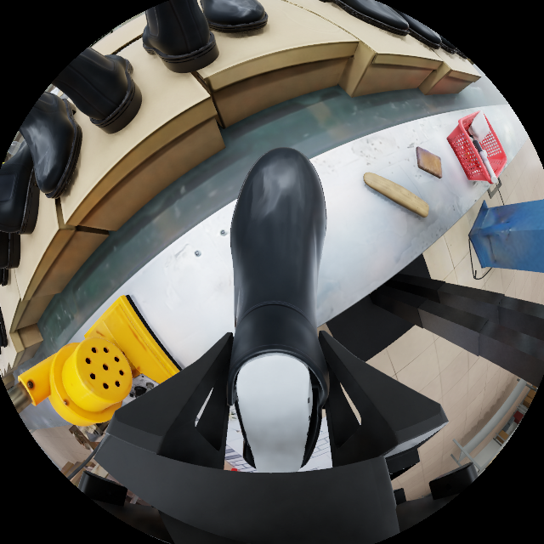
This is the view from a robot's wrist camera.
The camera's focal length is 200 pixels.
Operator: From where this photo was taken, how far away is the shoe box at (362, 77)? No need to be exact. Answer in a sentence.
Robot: It's roughly 20 cm from the lens.
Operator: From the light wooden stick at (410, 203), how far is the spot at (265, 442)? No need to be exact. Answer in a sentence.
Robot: It's about 35 cm.
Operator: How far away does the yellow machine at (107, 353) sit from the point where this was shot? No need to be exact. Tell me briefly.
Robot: Close to 18 cm.
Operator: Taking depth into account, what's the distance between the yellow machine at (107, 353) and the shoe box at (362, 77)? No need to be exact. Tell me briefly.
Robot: roughly 58 cm
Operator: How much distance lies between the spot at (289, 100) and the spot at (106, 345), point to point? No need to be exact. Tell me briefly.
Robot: About 48 cm apart.
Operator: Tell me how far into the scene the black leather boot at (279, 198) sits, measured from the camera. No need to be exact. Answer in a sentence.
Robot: The camera is 15 cm from the black leather boot at (279, 198).
